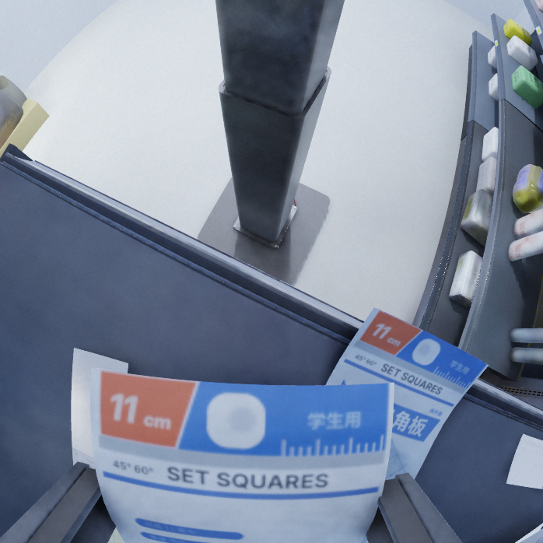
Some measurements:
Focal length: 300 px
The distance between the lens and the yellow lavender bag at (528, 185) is 754 millimeters.
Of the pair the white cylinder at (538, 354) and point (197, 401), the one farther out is the white cylinder at (538, 354).
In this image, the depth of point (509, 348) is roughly 777 millimeters.
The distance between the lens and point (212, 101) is 1338 millimeters.
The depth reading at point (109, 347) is 136 millimeters.
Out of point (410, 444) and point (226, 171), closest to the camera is point (410, 444).
